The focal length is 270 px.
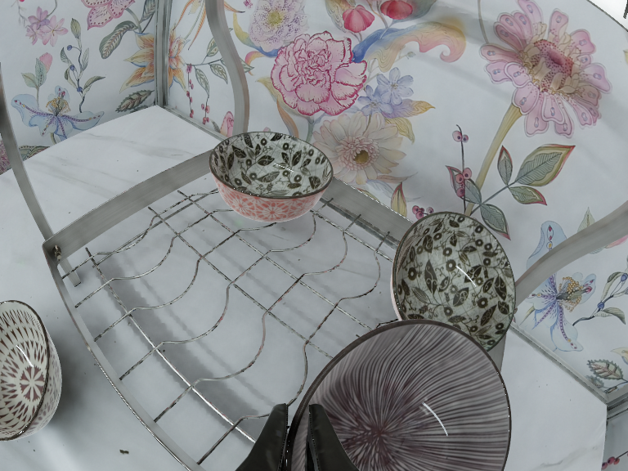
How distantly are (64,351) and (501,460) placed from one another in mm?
331

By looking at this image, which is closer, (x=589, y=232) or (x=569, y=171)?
(x=589, y=232)

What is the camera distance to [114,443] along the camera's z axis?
0.408 ft

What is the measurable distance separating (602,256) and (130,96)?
941 mm

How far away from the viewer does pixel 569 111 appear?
17.5 cm

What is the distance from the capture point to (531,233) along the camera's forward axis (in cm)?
26.7

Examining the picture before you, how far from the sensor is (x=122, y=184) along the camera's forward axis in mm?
321

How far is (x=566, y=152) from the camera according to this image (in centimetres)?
19.8

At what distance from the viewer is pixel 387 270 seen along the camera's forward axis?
312mm

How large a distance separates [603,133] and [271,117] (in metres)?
0.469

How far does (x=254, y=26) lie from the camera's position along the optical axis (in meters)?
0.342

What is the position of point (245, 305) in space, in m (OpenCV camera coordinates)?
(-0.064, 0.066, 0.244)

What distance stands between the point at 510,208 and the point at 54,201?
24.53 inches

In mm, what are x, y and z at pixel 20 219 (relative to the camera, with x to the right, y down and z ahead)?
(-427, -23, 228)

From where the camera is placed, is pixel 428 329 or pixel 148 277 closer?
pixel 428 329

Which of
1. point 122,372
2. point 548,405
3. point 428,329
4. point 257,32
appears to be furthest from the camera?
point 257,32

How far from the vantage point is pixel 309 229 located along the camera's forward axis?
0.333 meters
